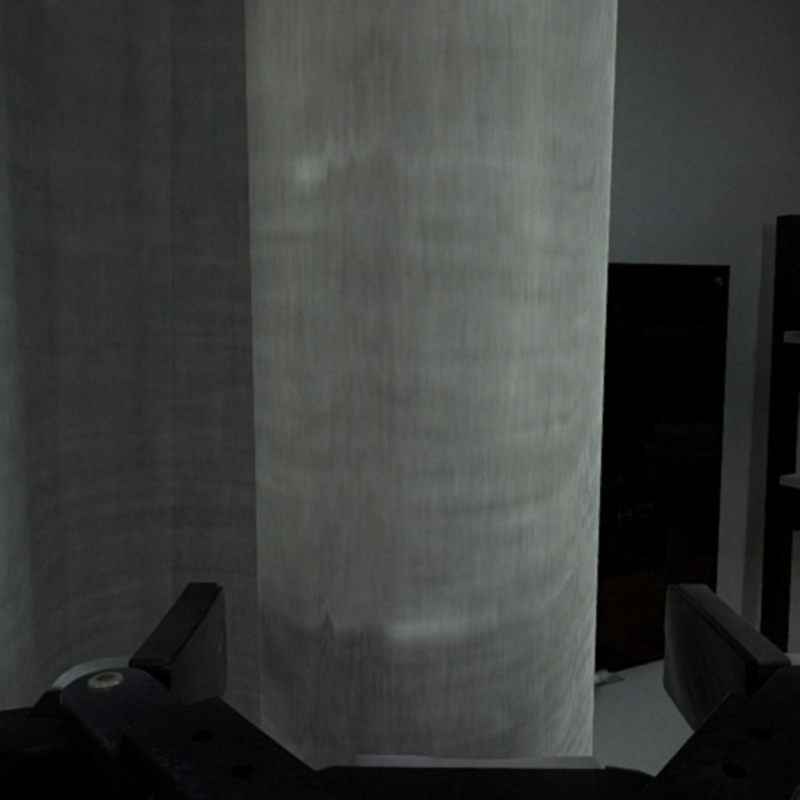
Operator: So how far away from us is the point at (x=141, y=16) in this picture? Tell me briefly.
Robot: Close to 0.239 m.
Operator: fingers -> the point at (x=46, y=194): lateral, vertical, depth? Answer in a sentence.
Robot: That's 0.106 m to the left, 0.094 m up and 0.061 m forward.
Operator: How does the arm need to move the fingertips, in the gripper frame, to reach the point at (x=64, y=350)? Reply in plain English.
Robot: 0.105 m to the left, 0.051 m up and 0.065 m forward in the hand's frame.
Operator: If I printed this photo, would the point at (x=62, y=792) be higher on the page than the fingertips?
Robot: No.
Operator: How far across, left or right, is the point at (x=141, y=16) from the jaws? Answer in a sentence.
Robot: It comes to 0.086 m to the left.
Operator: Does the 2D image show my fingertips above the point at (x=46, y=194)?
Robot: No.
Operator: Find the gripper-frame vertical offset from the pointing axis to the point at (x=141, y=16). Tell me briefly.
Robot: Just 0.149 m up.
